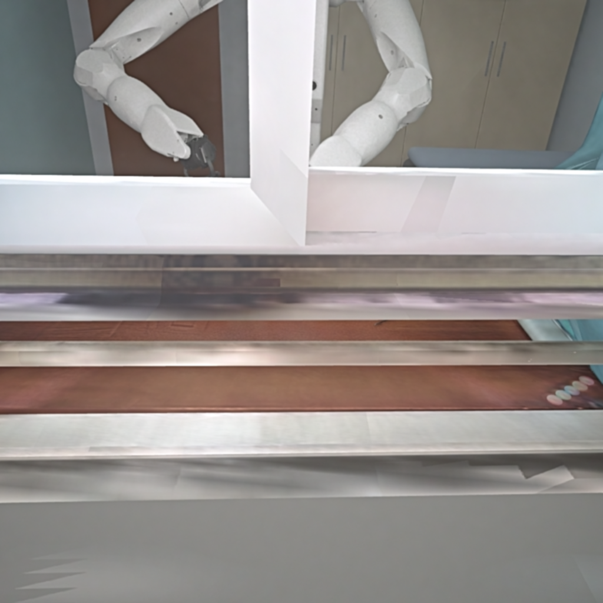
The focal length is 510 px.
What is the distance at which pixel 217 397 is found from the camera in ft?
2.848

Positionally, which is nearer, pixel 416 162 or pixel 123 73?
pixel 123 73

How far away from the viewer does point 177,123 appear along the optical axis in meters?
1.169

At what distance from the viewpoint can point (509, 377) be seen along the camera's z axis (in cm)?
94.8

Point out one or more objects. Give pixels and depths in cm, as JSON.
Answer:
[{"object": "long rail", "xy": [73, 358], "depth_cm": 71.9}]

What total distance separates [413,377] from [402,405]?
0.082 metres

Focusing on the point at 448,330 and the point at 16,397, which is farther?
the point at 448,330

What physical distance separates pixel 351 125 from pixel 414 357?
22.61 inches

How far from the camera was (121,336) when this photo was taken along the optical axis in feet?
3.318

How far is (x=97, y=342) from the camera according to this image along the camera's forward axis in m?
0.731

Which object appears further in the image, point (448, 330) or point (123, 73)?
point (123, 73)

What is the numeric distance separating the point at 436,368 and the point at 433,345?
0.767 ft

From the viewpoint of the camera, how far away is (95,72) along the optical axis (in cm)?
128.0

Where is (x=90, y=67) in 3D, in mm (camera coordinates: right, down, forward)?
(-531, -589, 1292)

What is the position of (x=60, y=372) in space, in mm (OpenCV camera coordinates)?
(-426, 126, 909)

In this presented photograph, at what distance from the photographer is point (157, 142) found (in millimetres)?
1188

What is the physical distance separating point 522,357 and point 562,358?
0.059 meters

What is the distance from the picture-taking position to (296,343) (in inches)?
29.16
